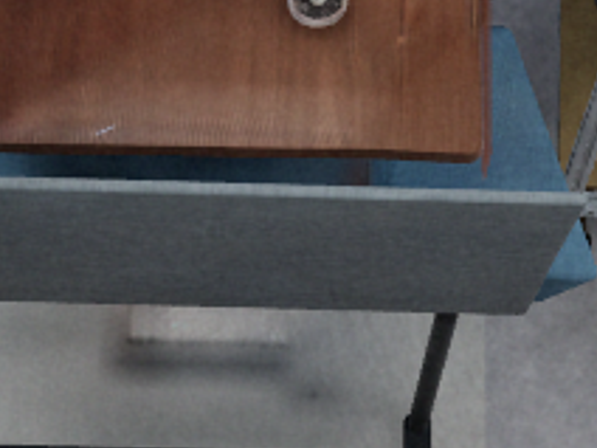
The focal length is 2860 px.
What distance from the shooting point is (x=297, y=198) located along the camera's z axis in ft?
6.920

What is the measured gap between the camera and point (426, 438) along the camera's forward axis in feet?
9.500

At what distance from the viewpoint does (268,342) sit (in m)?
2.940

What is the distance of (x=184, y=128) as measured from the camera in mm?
2276

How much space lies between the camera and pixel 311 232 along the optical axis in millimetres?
2224

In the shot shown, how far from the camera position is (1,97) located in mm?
2279

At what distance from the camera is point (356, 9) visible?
2.315m

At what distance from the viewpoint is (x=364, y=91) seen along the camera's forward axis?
2.291 meters

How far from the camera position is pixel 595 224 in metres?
2.995
